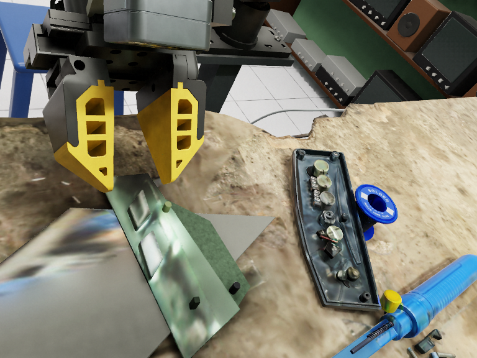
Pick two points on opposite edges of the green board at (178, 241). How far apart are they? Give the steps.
Real size ≈ 13.9 cm
Edges: (146, 173), (219, 329)
Size in pixels = √((219 − 146)² + (329 − 173)²) = 172 px
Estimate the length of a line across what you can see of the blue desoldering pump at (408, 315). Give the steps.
Real size ≈ 3.7 cm
Edges: (398, 293), (417, 335)
Size in pixels = √((417 − 398)² + (335 − 293)²) = 46 px
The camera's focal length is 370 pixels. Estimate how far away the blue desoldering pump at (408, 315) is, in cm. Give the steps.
Depth = focal length × real size ÷ size in pixels = 370 × 3.7 ÷ 46 = 29.8 cm
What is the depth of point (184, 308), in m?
0.255
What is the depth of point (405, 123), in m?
0.617
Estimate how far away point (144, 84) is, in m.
0.275
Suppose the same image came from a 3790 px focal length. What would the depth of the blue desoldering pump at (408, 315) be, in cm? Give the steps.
Depth = focal length × real size ÷ size in pixels = 3790 × 3.7 ÷ 46 = 304.8 cm
